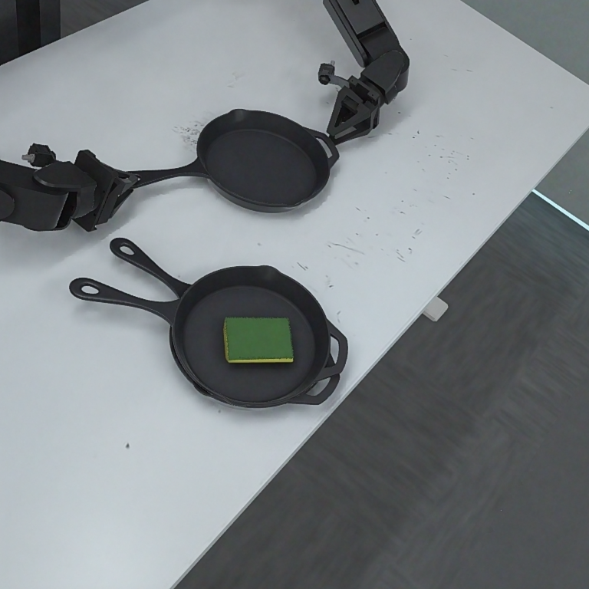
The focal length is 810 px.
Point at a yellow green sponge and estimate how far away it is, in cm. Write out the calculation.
Location: (261, 340)
Edges: (223, 339), (291, 339)
Span in the image = 291 - 223 = 68 px
Real span ~ 9.3 cm
Depth = focal length * real span / span in the image = 810 * 9.3 / 68 = 110.8 cm
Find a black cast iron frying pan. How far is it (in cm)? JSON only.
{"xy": [264, 157], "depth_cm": 140.0}
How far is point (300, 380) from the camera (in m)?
1.144
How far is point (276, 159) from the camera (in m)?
1.407
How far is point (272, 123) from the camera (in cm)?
143.2
